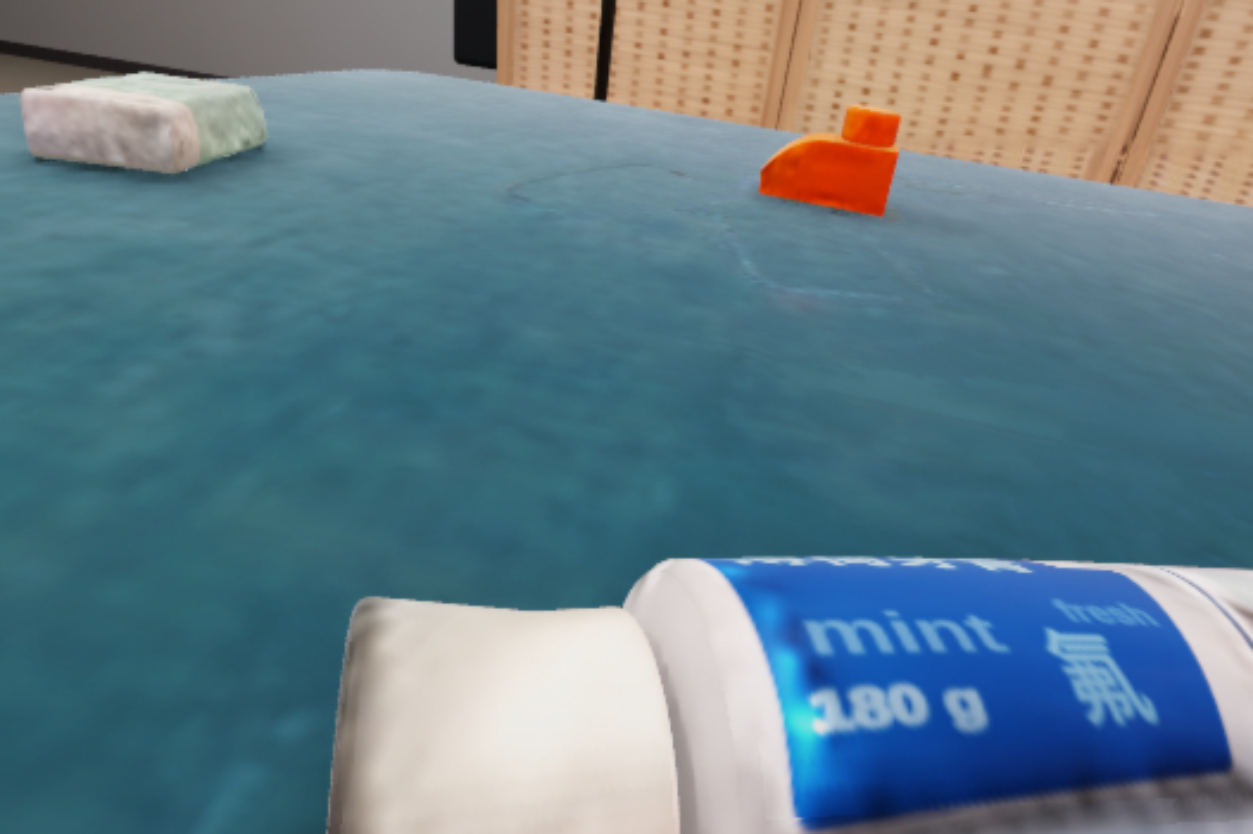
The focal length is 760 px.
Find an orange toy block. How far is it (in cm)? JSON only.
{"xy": [859, 162], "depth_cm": 37.4}
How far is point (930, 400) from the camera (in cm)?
19.4
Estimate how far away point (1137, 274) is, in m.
0.341
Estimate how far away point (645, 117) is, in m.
0.599
